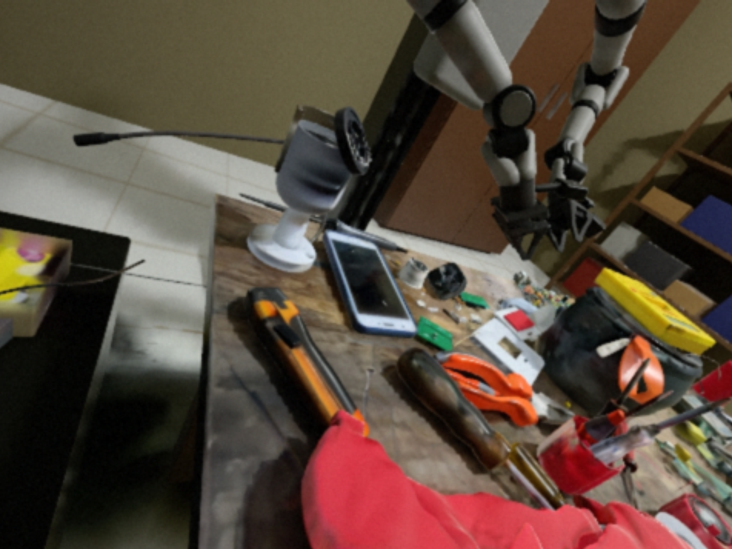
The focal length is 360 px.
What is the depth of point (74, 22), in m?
1.320
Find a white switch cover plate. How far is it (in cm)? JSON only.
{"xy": [492, 332], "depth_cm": 47.6}
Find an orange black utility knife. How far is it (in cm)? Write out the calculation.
Location: (282, 345)
Endpoints: (284, 376), (322, 353)
Apparent size = √((322 − 284)² + (376 − 353)²) = 44 px
True size ≈ 3.2 cm
Depth = focal length × true size / apparent size = 360 × 3.2 / 44 = 26.2 cm
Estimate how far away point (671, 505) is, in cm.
34.5
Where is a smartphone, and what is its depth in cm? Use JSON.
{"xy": [368, 277], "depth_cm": 41.7}
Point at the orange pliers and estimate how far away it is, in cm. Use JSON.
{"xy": [517, 399], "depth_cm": 35.6}
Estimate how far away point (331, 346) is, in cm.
32.0
